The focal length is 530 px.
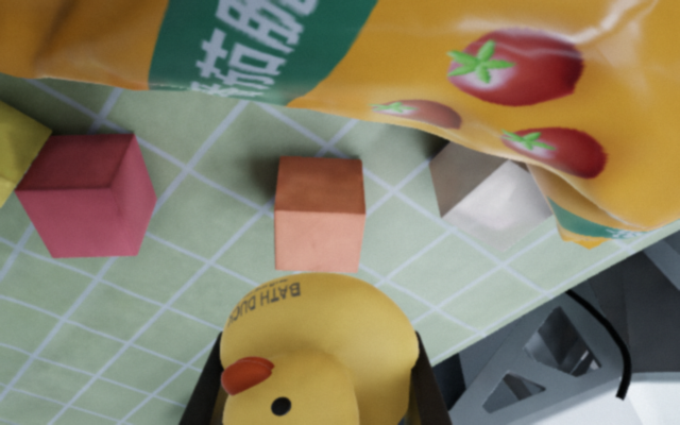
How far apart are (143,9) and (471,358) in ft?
5.59

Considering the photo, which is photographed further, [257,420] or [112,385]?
[112,385]

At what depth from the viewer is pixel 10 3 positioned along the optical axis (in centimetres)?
11.1

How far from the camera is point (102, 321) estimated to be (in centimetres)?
30.4

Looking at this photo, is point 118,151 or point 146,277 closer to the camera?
point 118,151

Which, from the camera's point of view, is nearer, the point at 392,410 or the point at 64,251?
the point at 392,410

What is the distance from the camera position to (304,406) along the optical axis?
95 millimetres

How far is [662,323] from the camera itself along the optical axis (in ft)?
1.43

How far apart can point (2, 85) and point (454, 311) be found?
242 mm

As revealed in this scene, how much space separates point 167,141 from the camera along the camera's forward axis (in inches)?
8.70

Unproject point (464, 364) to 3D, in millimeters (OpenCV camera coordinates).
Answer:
(396, 484, 1688)

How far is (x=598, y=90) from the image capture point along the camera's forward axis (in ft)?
0.30

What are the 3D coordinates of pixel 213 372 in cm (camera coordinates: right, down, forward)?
(-2.8, 3.6, 11.9)

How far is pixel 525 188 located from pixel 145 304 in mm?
210

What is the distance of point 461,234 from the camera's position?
263 mm

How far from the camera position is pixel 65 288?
28.4 centimetres

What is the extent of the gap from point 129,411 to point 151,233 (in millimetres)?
188
